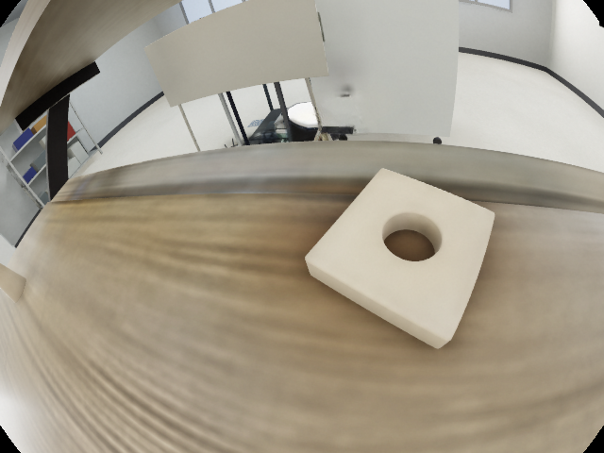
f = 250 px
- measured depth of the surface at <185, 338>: 7 cm
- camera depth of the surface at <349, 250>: 7 cm
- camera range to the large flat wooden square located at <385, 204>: 7 cm
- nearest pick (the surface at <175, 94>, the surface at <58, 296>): The surface at <58, 296>
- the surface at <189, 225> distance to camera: 10 cm
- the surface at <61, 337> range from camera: 7 cm
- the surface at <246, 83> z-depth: 100 cm
